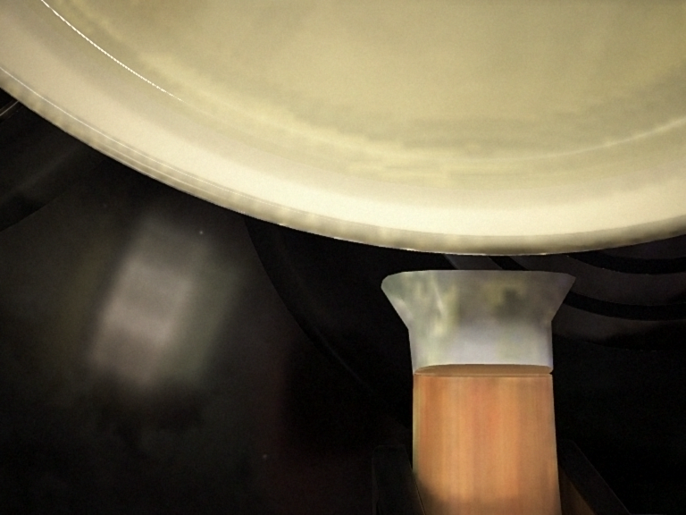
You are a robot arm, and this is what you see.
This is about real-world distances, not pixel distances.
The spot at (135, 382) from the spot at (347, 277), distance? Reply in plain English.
I get 5.9 cm.

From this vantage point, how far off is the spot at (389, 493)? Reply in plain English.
That's 14.0 cm.

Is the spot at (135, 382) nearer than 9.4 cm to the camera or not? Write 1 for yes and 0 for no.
0

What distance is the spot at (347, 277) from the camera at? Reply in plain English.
20.9 cm.

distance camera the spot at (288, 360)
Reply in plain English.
Close to 20.5 cm.

